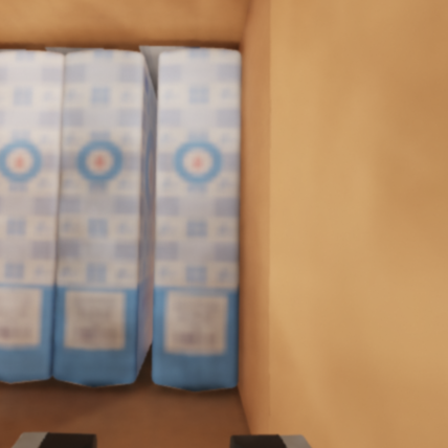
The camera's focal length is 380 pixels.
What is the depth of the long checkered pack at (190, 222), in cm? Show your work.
Physical size ≈ 35.2 cm
Endpoints: (190, 47), (190, 391)
Size in pixels = 391 - 47 = 344 px
Depth = focal length * physical size / size in pixels = 380 * 35.2 / 344 = 38.9 cm
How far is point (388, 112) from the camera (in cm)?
15.0
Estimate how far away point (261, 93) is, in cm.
27.9
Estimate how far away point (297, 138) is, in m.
0.212
